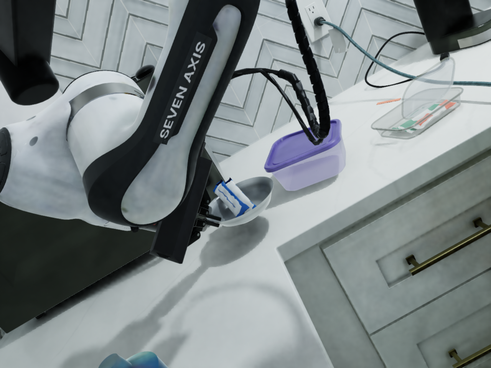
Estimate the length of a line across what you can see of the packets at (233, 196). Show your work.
True size ≈ 3.9 cm
Endpoints: (225, 204), (241, 190)
Size in the image = √((241 − 225)² + (204 − 190)²) = 21 px
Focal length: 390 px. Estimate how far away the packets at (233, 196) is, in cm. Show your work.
Distance from the camera = focal length × true size / size in the image = 390 × 3.9 / 21 = 72.4 cm
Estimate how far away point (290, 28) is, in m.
1.130
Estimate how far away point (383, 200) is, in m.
0.619
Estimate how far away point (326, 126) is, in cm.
37.9
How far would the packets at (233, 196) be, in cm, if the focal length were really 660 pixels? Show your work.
Distance from the camera = focal length × true size / size in the image = 660 × 3.9 / 21 = 122.6 cm
